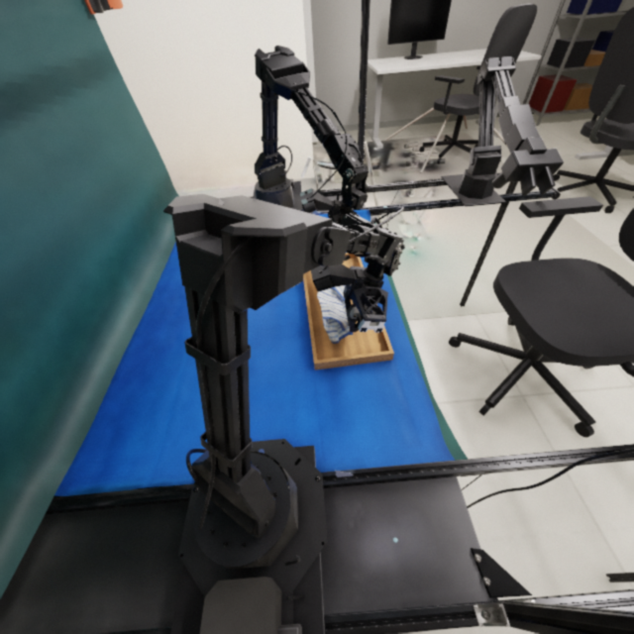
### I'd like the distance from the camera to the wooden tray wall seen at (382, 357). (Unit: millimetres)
630 millimeters.

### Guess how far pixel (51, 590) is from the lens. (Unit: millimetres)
423 millimeters.

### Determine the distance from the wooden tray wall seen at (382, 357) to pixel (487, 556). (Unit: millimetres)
344 millimeters.

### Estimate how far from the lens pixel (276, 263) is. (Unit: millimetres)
176 millimeters.

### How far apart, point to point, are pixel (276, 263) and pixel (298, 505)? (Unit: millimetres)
403 millimeters.

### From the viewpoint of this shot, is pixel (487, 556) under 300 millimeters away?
No.

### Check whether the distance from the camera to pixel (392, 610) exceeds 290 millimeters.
Yes.

